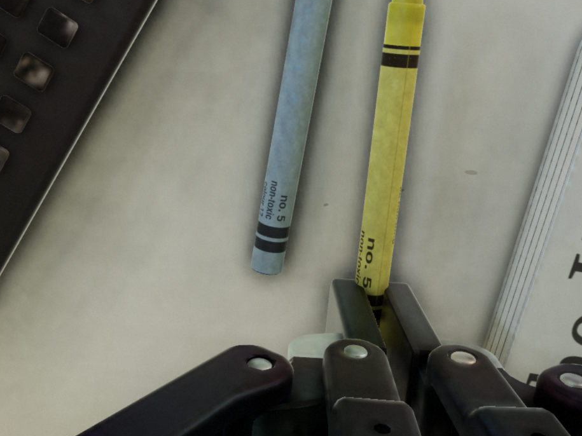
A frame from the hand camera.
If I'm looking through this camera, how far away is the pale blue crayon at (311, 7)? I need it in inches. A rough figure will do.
6 inches
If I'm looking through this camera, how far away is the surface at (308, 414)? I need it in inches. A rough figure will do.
5 inches
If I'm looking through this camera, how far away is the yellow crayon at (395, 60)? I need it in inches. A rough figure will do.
6 inches
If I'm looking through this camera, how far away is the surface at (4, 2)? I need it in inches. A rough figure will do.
5 inches
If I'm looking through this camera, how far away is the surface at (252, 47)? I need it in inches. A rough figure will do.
6 inches
